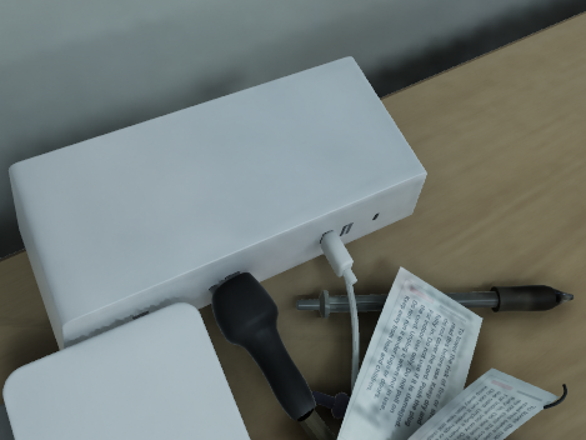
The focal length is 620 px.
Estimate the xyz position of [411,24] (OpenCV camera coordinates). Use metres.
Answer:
(0.105, -0.173, 0.530)

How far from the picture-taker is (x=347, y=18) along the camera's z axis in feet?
1.538

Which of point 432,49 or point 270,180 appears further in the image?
point 432,49

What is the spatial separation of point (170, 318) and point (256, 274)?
0.175ft

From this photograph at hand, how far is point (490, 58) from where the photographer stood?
1.288 ft

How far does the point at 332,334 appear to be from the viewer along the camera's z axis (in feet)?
1.005

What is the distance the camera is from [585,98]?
15.27 inches

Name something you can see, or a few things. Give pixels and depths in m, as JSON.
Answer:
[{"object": "white power adapter", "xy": [153, 405], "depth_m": 0.247}, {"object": "black pen", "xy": [552, 299], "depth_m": 0.313}, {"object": "white usb plug", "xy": [339, 263], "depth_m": 0.285}, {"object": "white box", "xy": [124, 255], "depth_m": 0.251}]

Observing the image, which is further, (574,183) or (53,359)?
(574,183)

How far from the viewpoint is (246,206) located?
26.6cm

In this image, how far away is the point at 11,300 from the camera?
0.297 meters

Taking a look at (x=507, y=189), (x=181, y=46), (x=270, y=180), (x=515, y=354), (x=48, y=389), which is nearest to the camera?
(x=48, y=389)

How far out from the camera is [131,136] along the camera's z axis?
0.898ft

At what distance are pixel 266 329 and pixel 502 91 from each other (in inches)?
8.83

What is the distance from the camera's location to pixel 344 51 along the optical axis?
0.511 metres

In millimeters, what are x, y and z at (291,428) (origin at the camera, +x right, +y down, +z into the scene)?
(0, 94, 287)

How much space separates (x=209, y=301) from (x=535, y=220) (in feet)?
0.616

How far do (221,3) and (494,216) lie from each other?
211mm
